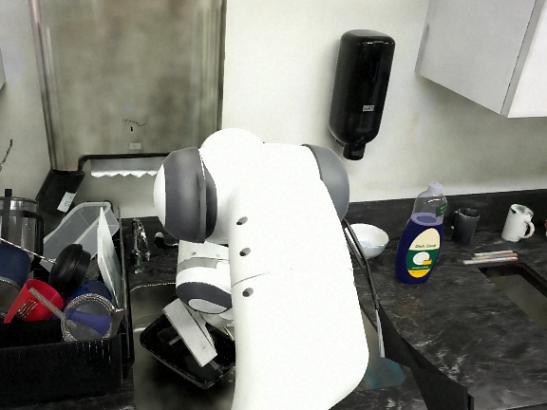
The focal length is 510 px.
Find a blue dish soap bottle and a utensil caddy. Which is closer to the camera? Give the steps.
Blue dish soap bottle: pixel (423, 248), depth ≈ 120.6 cm
Utensil caddy: pixel (20, 368), depth ≈ 84.1 cm
Comparison: 84.1 < 120.6
Closer: utensil caddy
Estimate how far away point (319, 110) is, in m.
1.256
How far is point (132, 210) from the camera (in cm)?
128.3
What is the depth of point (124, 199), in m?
1.265
